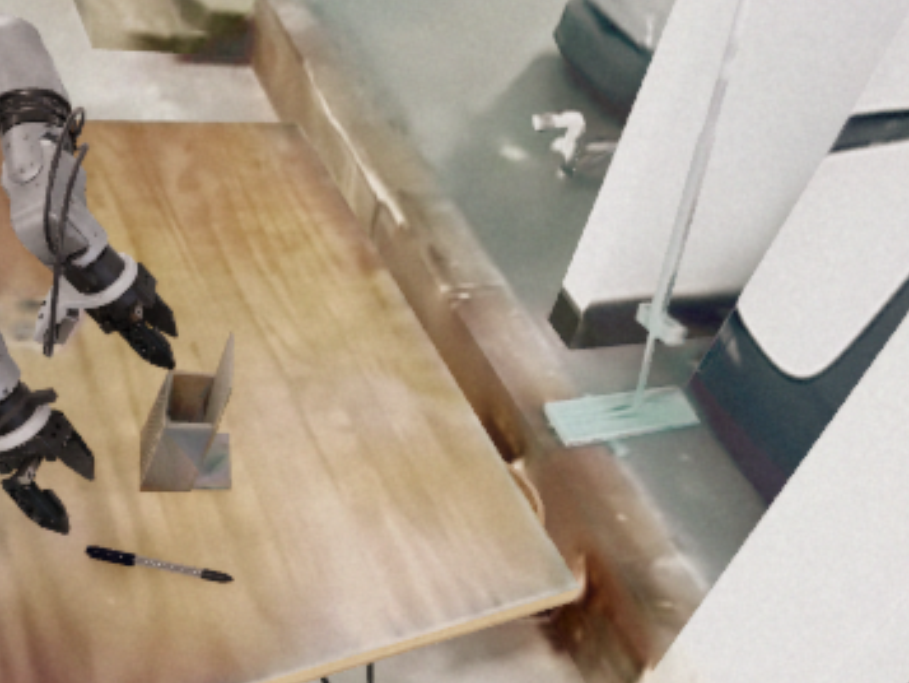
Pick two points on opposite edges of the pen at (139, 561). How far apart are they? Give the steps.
Physical size ≈ 14.5 cm
Edges: (84, 550), (234, 580)
Size in pixels = √((234 − 84)² + (580 − 550)²) = 153 px
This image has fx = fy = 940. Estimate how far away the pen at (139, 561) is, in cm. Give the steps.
Depth = focal length × physical size ÷ size in pixels = 940 × 14.5 ÷ 153 = 89.1 cm
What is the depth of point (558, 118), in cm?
252.3
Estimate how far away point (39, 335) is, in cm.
89.6
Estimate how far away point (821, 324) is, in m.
1.720
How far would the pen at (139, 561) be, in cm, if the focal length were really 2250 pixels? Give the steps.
Depth = focal length × physical size ÷ size in pixels = 2250 × 14.5 ÷ 153 = 213.2 cm
